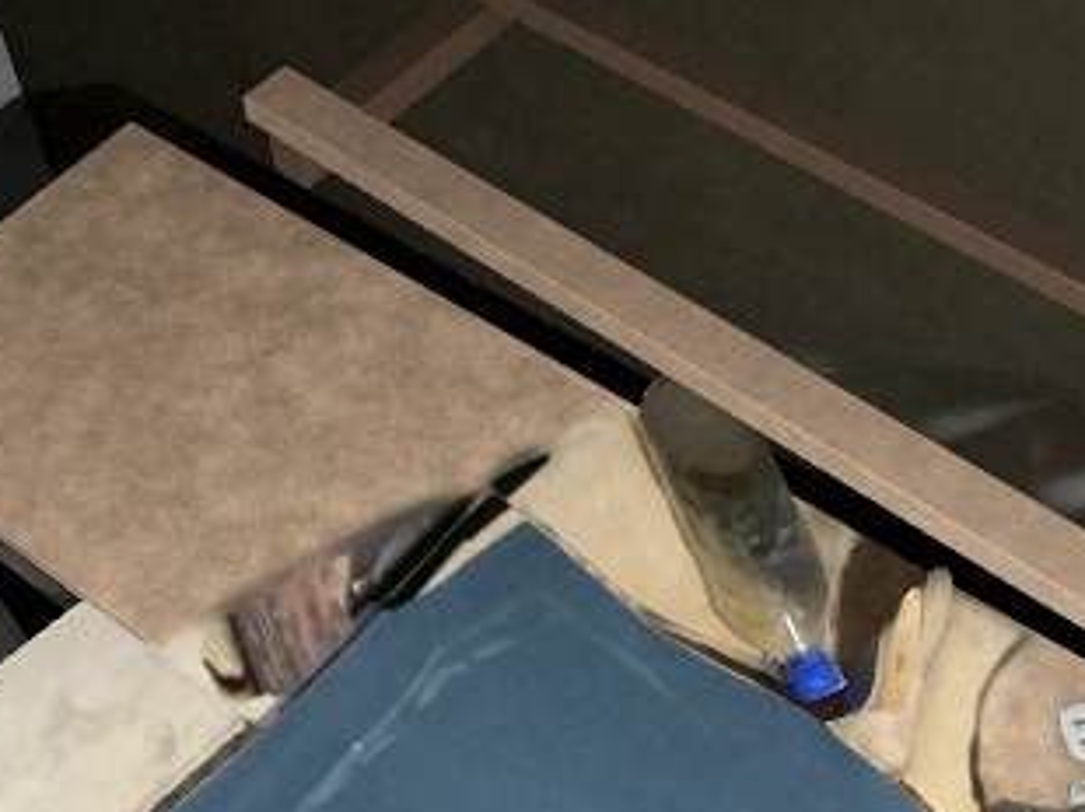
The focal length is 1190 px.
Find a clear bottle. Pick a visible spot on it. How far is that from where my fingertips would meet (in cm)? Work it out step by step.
Where the fingertips would meet: at (406, 607), depth ≈ 7.0 cm
Clear bottle: at (726, 519), depth ≈ 81.4 cm
Ahead = object depth − fingertip depth = 81.4 − 7.0 = 74.4 cm
Right of the fingertips ≈ 19.1 cm
Down from the fingertips ≈ 0.7 cm
Total distance = √(ahead² + right² + down²) = √(74.4² + 19.1² + 0.7²) = 76.8 cm
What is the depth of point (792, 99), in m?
0.750
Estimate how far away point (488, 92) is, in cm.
92.8
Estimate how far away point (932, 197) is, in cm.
70.7
